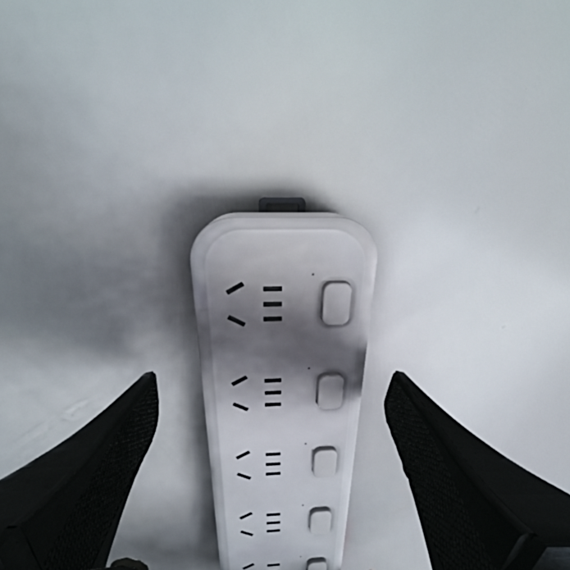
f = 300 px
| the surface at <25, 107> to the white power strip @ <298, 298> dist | 12.6 cm |
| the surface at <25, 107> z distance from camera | 11.2 cm |
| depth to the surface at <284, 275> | 11.3 cm |
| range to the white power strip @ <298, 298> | 11.7 cm |
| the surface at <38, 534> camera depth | 6.3 cm |
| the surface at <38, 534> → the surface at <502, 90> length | 20.3 cm |
